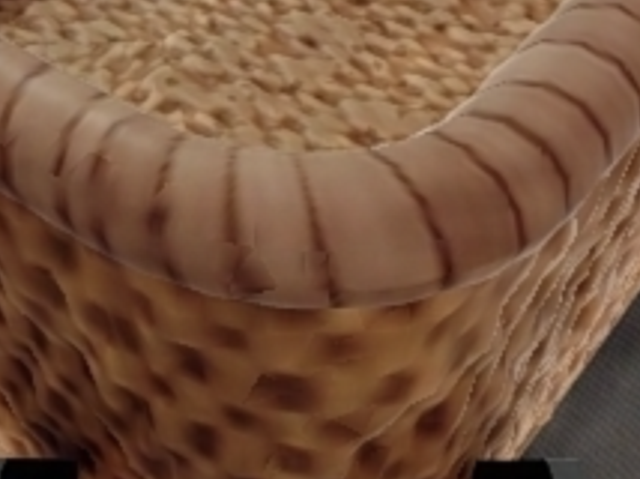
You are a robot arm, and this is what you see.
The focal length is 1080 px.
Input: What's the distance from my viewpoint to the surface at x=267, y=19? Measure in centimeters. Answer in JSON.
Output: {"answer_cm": 29.8}
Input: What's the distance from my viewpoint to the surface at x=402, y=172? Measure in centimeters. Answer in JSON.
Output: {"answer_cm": 8.7}
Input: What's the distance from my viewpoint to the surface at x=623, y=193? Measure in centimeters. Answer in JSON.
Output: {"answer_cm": 13.7}
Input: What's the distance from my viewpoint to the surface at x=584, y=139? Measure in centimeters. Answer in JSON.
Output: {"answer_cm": 9.4}
